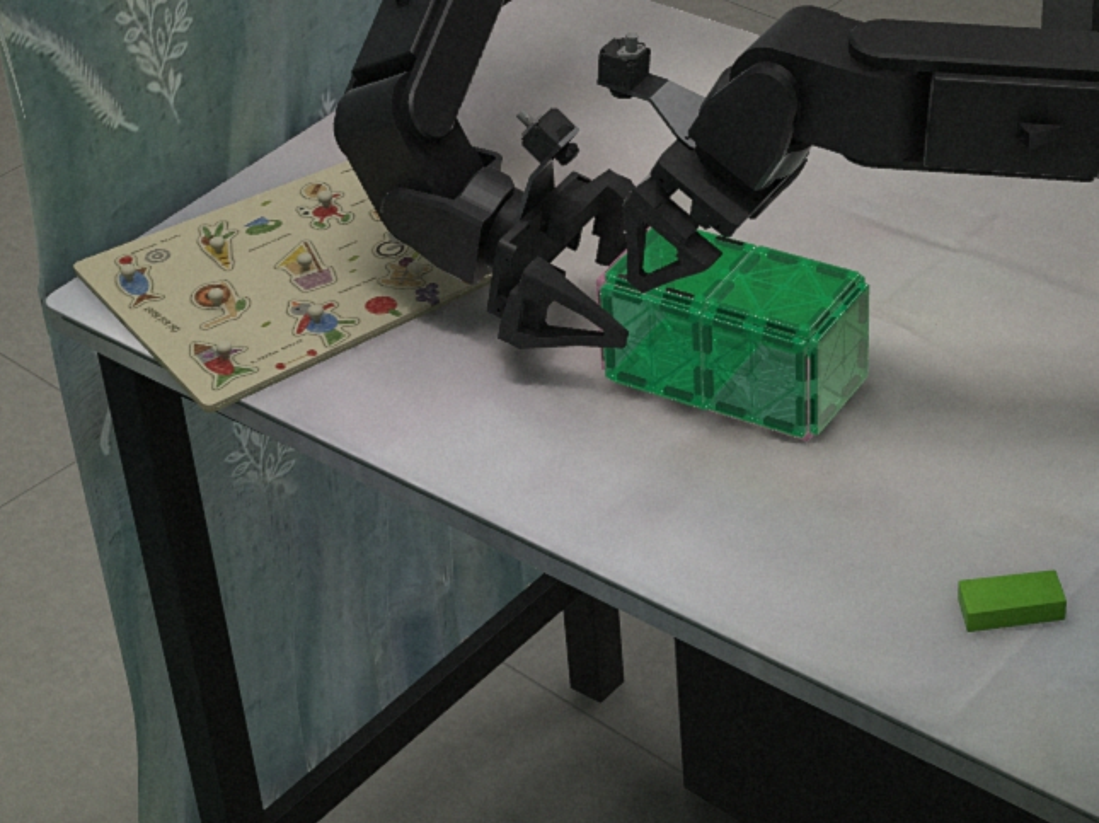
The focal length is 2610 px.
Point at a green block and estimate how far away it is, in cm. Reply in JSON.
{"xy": [1024, 592], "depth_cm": 152.4}
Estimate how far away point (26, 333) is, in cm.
322.1
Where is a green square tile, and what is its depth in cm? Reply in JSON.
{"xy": [663, 328], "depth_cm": 168.7}
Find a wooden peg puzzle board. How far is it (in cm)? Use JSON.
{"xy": [273, 215], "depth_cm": 195.2}
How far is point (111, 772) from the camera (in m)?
2.58
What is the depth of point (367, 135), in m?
1.76
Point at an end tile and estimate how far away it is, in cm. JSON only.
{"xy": [827, 397], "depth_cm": 166.9}
